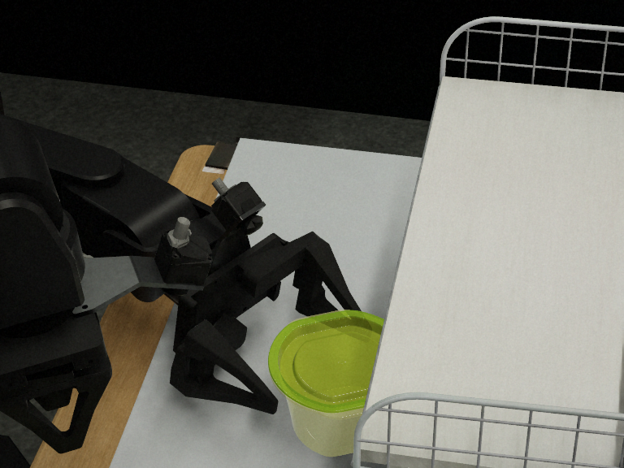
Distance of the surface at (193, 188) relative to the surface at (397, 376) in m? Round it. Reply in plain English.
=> About 0.6 meters, straight-line.
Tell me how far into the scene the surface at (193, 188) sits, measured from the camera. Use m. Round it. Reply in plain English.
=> Roughly 1.5 meters from the viewpoint.
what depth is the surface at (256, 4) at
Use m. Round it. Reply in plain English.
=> That's 2.2 meters.
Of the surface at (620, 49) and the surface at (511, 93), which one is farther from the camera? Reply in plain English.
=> The surface at (620, 49) lies farther out.
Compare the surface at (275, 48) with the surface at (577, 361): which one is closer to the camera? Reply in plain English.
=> It looks like the surface at (577, 361) is nearer.
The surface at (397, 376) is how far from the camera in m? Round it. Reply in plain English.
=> The depth is 1.0 meters.
